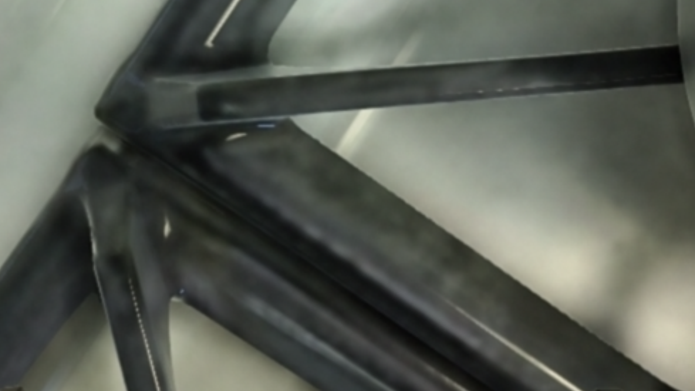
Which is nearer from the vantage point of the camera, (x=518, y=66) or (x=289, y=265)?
(x=518, y=66)

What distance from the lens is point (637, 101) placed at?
0.866 ft

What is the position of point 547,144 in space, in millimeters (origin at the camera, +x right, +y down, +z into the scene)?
(44, -11, 264)

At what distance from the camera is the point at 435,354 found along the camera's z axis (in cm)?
23.3

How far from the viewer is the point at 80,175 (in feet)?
0.73

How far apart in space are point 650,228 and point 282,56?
0.09 meters

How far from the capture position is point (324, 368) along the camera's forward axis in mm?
235

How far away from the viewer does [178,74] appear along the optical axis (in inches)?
8.67

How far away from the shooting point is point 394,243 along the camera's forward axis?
0.23 metres

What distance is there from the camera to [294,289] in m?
0.23

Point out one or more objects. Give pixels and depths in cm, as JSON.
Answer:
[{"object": "burner grate", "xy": [279, 303], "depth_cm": 22.9}]

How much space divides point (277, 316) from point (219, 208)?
0.93 inches

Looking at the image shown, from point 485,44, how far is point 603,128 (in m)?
0.03

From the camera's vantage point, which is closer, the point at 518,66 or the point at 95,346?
the point at 518,66

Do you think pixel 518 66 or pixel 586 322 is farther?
pixel 586 322

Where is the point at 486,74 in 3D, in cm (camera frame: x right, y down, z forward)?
(2.4, -2.1, 20.5)

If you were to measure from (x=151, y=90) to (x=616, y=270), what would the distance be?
0.11 meters

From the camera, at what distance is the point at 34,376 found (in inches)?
9.18
